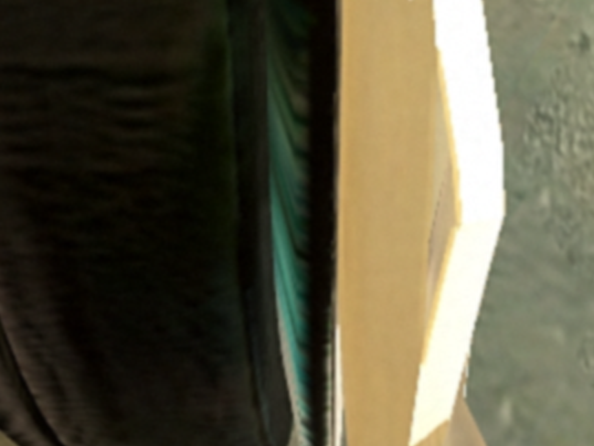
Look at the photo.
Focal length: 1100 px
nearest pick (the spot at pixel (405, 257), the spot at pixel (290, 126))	the spot at pixel (405, 257)
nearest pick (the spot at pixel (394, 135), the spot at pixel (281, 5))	the spot at pixel (394, 135)
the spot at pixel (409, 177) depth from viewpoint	12 centimetres
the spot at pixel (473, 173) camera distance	12 centimetres
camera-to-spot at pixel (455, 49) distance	11 centimetres
